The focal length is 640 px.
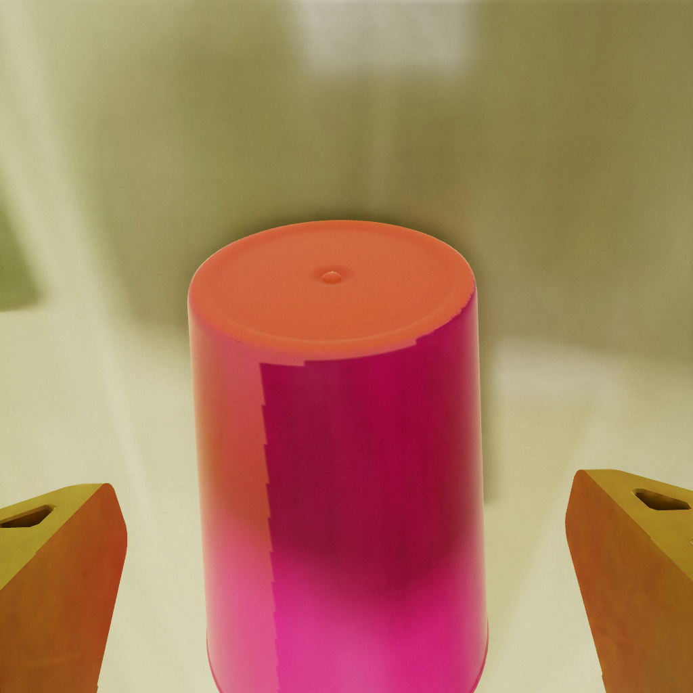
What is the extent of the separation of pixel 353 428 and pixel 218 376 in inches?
0.76

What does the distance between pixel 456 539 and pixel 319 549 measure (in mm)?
23

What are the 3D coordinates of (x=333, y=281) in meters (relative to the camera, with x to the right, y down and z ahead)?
(-0.002, -0.009, 0.093)

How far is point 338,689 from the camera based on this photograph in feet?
0.344

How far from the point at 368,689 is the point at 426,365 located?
0.060 m

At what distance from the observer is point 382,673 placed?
10.4 cm

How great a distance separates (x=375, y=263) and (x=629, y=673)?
6.4 centimetres

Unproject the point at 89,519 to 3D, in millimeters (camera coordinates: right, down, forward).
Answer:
(-36, 24, 89)

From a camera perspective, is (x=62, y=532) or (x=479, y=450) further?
(x=479, y=450)

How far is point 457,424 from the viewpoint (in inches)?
3.56

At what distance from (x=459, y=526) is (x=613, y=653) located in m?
0.026

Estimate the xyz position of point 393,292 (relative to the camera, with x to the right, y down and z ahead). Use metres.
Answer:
(0.007, -0.007, 0.089)

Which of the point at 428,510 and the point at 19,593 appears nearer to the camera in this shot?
the point at 19,593

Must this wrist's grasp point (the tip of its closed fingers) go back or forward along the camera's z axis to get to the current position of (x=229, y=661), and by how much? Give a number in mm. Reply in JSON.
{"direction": "forward", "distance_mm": 18}

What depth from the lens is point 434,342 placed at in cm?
8.1

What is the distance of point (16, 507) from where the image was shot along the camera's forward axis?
86 mm

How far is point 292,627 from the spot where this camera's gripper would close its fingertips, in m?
0.022

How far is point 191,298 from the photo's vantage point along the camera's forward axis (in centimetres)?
8.9

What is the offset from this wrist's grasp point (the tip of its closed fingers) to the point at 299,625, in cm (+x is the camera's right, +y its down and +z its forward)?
(-0.6, 2.0, 0.1)

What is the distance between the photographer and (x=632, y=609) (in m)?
0.079

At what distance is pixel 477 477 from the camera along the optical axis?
10.3cm

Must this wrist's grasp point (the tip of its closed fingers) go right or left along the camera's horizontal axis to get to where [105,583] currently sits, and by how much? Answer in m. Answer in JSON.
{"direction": "left", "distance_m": 0.034}

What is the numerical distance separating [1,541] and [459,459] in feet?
0.200

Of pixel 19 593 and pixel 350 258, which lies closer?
pixel 19 593

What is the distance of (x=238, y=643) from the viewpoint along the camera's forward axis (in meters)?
0.110
